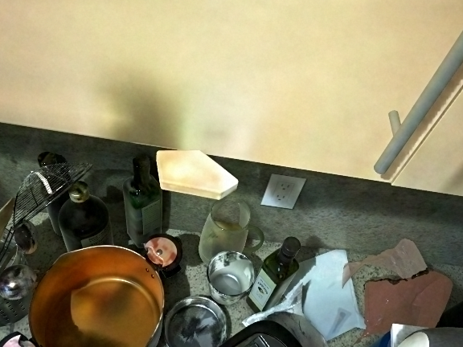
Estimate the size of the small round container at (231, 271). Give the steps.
Real size ≈ 10.8 cm
Edges: (227, 251), (235, 302)
Apparent size = √((235 − 227)² + (302 − 251)²) = 52 px
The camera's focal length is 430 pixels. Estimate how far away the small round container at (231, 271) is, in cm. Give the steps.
Depth = focal length × real size / apparent size = 430 × 10.8 / 52 = 89.3 cm
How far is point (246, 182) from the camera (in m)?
0.863
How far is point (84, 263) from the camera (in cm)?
84.0
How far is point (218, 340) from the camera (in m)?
0.877
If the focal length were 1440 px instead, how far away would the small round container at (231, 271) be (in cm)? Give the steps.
Depth = focal length × real size / apparent size = 1440 × 10.8 / 52 = 299.1 cm
